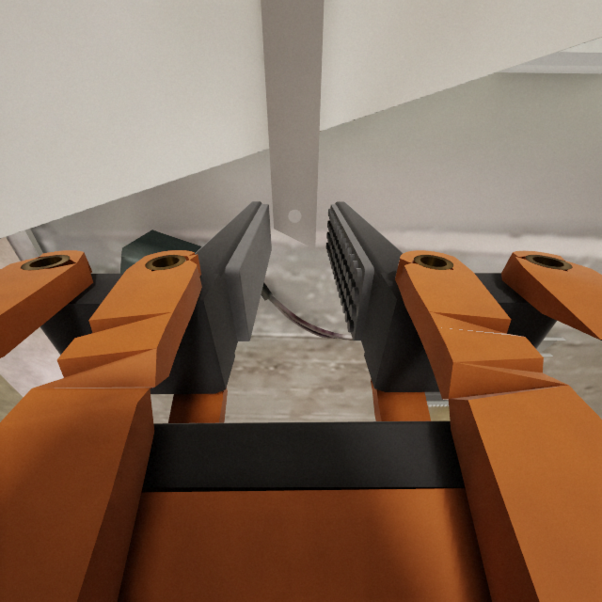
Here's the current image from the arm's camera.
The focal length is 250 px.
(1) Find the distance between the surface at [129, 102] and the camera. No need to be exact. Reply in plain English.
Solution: It's about 8 centimeters away.
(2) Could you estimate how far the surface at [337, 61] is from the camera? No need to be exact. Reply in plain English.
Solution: Approximately 8 centimeters.
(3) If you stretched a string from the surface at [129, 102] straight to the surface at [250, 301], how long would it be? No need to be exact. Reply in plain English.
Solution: The distance is about 8 centimeters.
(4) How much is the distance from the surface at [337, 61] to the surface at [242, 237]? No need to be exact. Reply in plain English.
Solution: Roughly 6 centimeters.
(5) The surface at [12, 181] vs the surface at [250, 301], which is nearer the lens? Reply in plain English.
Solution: The nearer one is the surface at [250, 301].
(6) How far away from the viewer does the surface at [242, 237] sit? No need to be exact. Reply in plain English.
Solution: Close to 7 centimeters.
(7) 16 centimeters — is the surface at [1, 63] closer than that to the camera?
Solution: Yes
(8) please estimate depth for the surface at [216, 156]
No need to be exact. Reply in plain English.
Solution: It's about 9 centimeters away.
